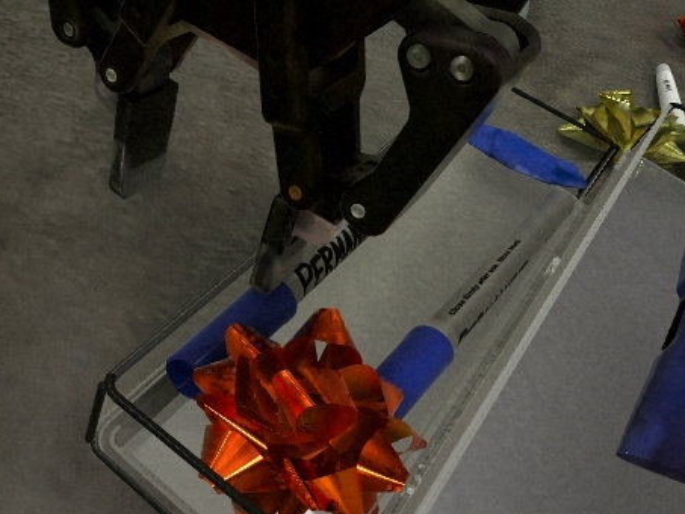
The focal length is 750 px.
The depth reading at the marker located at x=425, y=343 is 24 cm.
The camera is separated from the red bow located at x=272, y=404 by 21 cm.
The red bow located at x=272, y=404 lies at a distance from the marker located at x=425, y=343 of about 6 cm.
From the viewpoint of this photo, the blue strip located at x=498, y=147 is 36 cm away.
